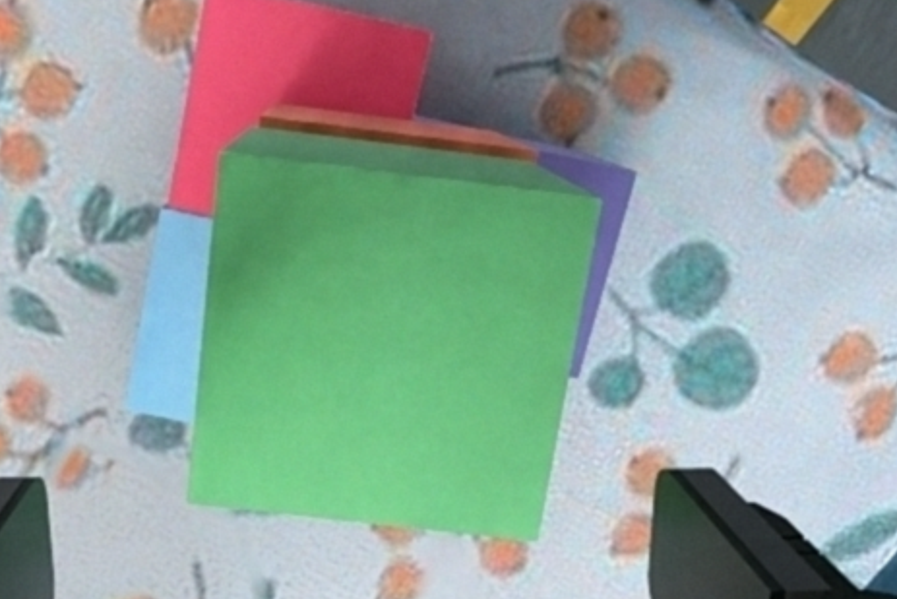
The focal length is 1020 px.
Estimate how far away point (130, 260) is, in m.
0.400
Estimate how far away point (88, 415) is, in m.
0.416
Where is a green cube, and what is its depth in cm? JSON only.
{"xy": [314, 394], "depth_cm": 19.6}
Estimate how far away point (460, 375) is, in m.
0.195
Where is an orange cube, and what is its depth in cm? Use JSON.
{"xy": [467, 142], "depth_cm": 25.3}
